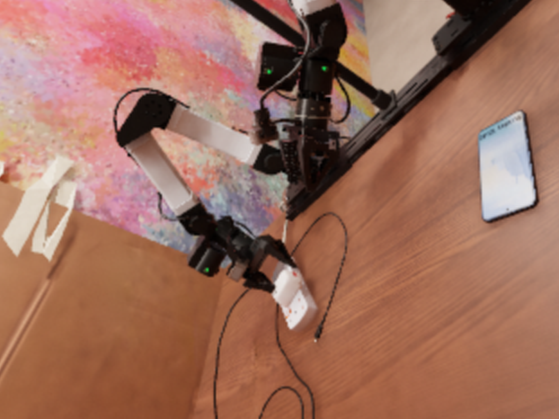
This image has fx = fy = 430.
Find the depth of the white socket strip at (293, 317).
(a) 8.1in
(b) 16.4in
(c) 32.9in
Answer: (c) 32.9in
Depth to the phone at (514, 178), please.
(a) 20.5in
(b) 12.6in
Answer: (a) 20.5in
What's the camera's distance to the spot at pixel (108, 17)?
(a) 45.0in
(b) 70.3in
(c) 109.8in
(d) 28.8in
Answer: (b) 70.3in
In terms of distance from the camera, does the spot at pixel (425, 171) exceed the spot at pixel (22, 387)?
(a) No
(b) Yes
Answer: (a) No
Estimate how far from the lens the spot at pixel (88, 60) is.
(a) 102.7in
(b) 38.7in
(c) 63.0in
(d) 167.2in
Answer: (c) 63.0in
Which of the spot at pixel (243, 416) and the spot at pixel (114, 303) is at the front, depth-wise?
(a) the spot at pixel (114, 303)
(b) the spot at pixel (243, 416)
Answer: (b) the spot at pixel (243, 416)
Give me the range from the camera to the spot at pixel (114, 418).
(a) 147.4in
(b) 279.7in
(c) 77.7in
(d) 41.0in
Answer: (d) 41.0in
